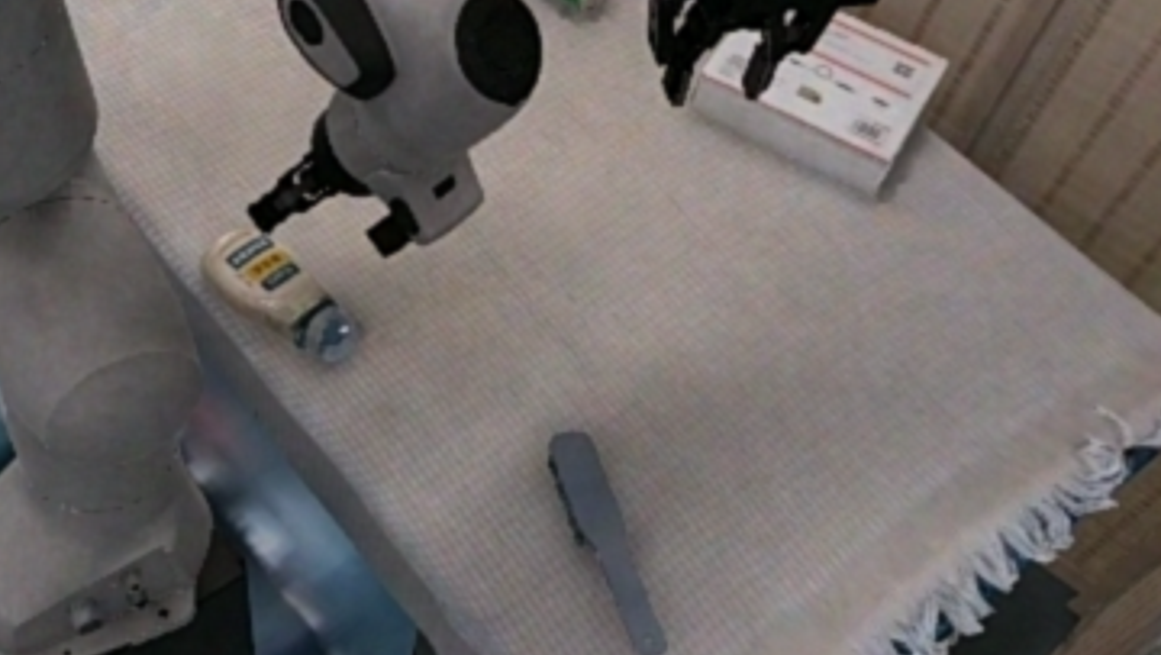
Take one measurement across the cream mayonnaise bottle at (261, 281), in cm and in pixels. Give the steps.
True size ≈ 7.4 cm
Edges: (235, 312), (289, 249)
Size in pixels = sqrt((289 - 235)^2 + (312 - 249)^2) = 83 px
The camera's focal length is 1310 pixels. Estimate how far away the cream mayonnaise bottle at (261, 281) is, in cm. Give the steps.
Distance from the camera = focal length * true size / size in pixels = 1310 * 7.4 / 83 = 116.8 cm
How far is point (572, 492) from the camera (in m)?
1.059
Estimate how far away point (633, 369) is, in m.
1.158
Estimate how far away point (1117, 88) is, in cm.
136.3
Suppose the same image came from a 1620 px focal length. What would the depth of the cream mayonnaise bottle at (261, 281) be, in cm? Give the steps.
Distance from the camera = focal length * true size / size in pixels = 1620 * 7.4 / 83 = 144.4 cm
